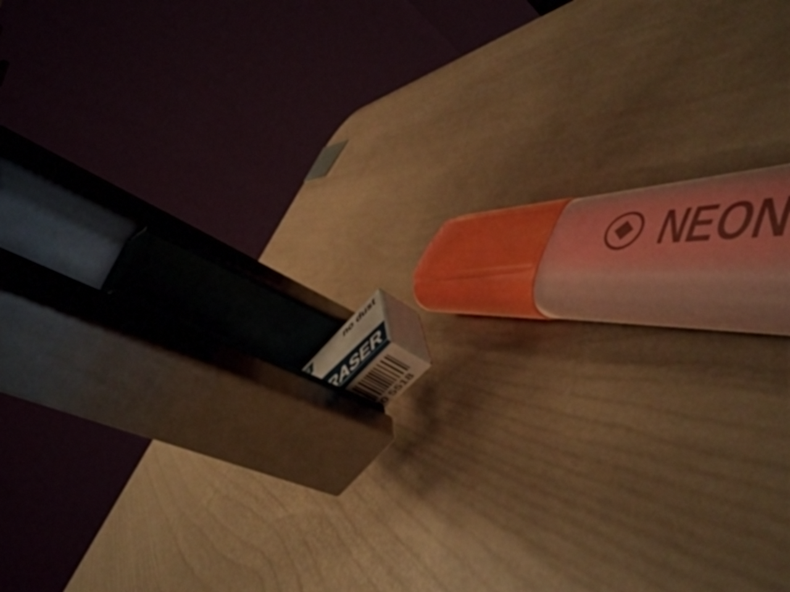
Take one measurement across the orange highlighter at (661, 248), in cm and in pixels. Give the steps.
Actual size ≈ 2.3 cm
Endpoints: (661, 185), (661, 326)
Size in the image = 326 - 185 = 141 px
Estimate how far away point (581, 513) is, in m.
0.085
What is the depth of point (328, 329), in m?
0.117
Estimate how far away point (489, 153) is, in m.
0.168
